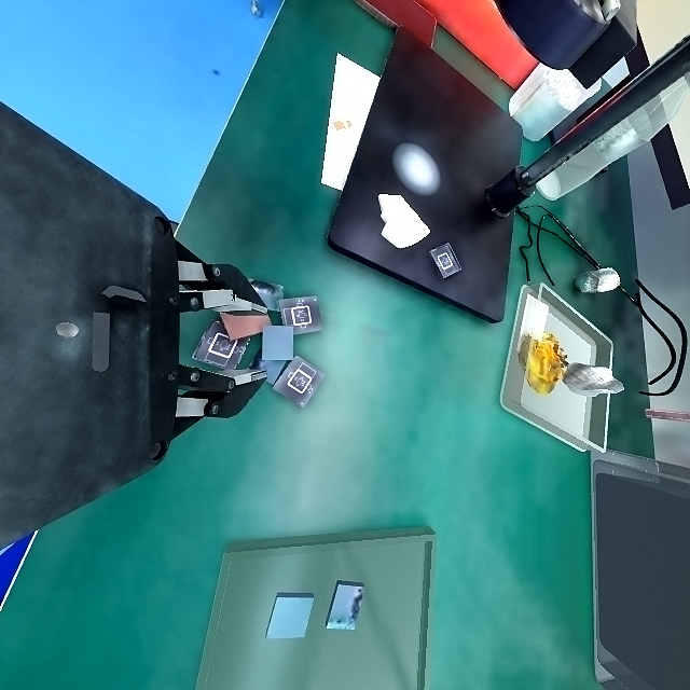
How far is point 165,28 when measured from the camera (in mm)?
998

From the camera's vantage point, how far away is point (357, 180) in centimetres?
25.0

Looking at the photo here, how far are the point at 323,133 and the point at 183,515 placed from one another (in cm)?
42.4

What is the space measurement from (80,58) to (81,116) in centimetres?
27.2

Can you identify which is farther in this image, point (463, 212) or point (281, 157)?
point (463, 212)

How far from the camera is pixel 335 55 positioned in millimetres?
284

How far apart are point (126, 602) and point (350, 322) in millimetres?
283

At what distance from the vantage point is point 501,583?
257mm

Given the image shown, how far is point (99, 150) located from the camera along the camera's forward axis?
33.50 inches

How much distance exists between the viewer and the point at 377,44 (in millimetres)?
312

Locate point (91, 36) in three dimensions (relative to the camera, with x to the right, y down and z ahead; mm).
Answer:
(-1079, -1312, 895)

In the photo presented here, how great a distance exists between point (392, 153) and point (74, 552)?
1.592 ft

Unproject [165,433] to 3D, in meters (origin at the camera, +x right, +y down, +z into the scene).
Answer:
(-0.057, 0.028, 0.066)

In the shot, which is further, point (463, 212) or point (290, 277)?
point (463, 212)

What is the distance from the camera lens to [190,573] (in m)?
0.17

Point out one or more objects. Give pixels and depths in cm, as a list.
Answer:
- black rectangular plate (473, 152): 32.7 cm
- shallow tray (569, 409): 33.9 cm
- dark grey container (630, 546): 28.3 cm

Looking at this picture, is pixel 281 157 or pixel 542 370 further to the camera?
pixel 542 370

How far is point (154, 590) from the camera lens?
0.16m
